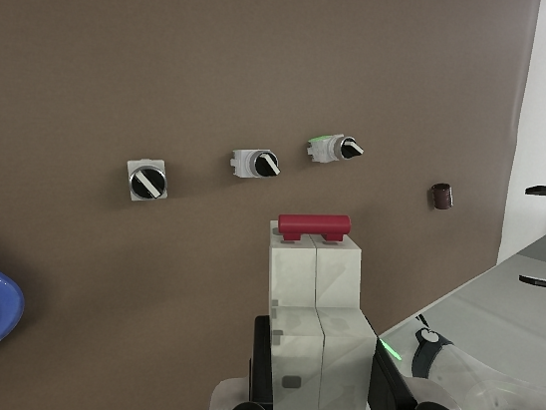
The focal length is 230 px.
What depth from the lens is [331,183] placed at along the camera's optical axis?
355mm

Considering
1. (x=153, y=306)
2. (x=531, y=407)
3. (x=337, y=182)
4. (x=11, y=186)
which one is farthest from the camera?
(x=531, y=407)

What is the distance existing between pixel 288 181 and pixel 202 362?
26.3 cm

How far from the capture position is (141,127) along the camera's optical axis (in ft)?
0.72

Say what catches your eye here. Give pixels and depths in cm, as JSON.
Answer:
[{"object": "white switch", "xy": [153, 177], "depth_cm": 17.9}, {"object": "white stepped block", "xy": [310, 360], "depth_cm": 8.5}]

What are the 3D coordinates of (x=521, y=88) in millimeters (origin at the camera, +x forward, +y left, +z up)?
(605, -619, 294)

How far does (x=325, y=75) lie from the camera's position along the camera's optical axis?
311mm

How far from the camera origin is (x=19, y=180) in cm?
18.3

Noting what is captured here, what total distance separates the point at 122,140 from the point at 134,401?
297 mm

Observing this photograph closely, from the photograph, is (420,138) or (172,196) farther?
(420,138)

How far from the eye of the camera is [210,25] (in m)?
0.23

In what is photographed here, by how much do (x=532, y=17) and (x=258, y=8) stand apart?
0.73 metres

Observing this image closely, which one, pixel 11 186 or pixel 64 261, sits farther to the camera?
pixel 64 261

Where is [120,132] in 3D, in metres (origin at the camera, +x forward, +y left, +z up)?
(0.211, 0.145, 0.069)

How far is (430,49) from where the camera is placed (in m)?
0.41

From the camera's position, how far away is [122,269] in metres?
0.24

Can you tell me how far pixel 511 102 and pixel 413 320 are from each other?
0.59m

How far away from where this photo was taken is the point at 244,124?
10.60 inches
